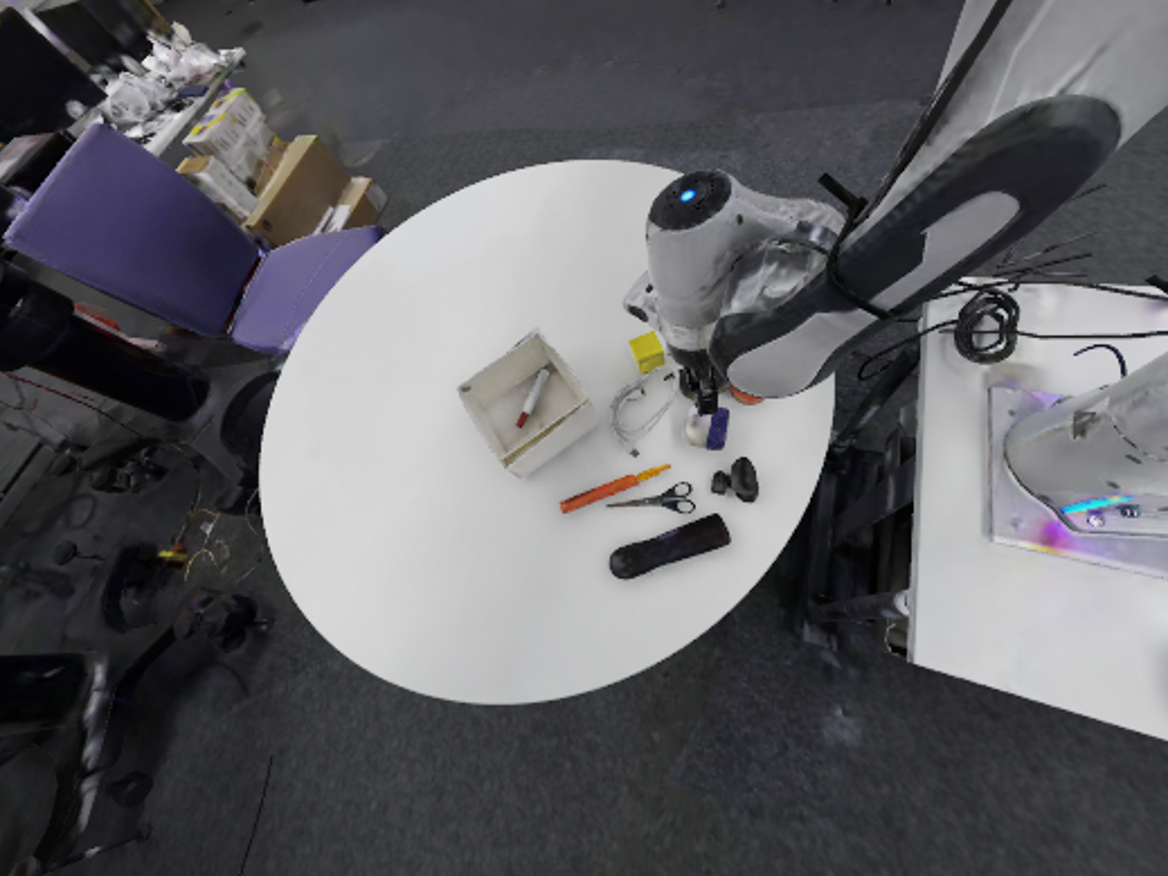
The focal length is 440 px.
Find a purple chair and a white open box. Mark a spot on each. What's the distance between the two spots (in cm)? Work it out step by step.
Purple chair: pixel (138, 239), depth ≈ 128.5 cm
White open box: pixel (532, 447), depth ≈ 73.3 cm
Offset across the image ≈ 134.0 cm
Depth offset = 128.5 − 73.3 = 55.2 cm
Total distance = √(offset across the image² + depth offset²) = √(134.0² + 55.2²) = 144.9 cm
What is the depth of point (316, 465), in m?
0.926
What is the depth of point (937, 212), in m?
0.226
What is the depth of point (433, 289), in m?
1.051
